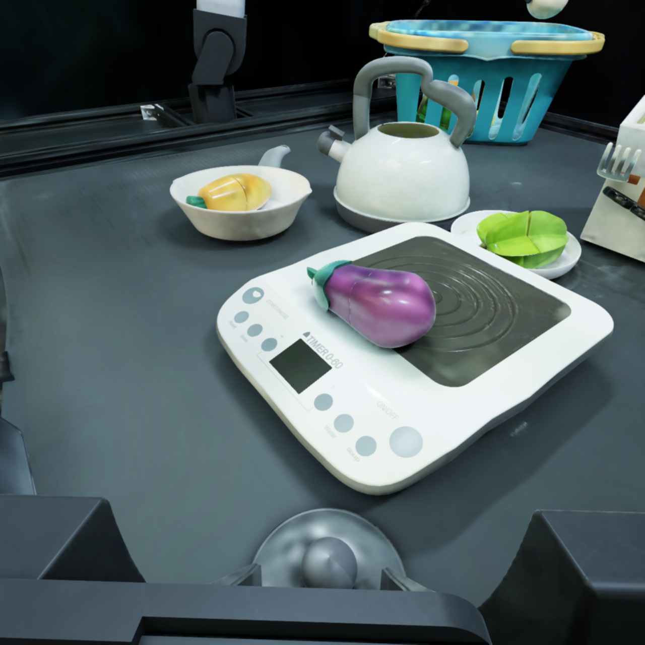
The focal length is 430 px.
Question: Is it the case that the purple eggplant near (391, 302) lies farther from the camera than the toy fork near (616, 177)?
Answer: No

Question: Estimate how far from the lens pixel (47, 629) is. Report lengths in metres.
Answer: 0.03

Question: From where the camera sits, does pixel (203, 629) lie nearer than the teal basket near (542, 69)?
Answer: Yes

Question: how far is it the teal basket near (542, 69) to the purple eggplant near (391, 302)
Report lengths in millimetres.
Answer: 486

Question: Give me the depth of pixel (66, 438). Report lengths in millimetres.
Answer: 211

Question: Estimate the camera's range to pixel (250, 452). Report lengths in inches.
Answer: 8

